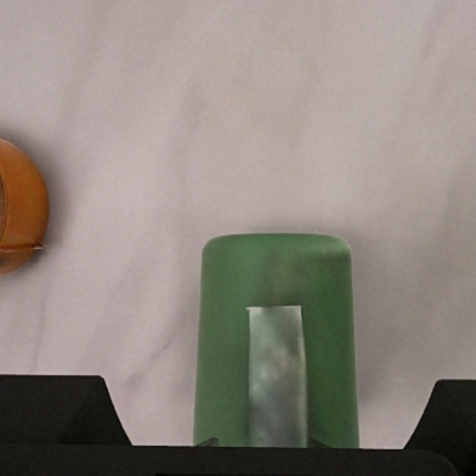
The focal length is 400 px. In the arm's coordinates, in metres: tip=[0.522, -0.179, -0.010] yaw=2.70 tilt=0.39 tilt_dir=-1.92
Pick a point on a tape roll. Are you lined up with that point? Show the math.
Tape roll: pixel (0, 243)
Where the gripper would land: (263, 442)
Error right in the picture ≈ -0.151 m
Error up in the picture ≈ 0.078 m
Picture right, in the arm's axes = (cos(yaw), sin(yaw)) = (cos(2.70), sin(2.70)) = (-0.904, 0.427)
Picture up, in the arm's axes = (-sin(yaw), cos(yaw)) = (-0.427, -0.904)
Move = error right * picture right + error up * picture up = -0.151 * (-0.904, 0.427) + 0.078 * (-0.427, -0.904) = (0.103, -0.135) m
Goal = tip + move = (0.522, -0.179) + (0.103, -0.135) = (0.625, -0.314) m
Length of the move = sqrt(0.103^2 + (-0.135)^2) = 0.170 m
Lined up (within 0.02 m)? 0.170 >= 0.02, so no
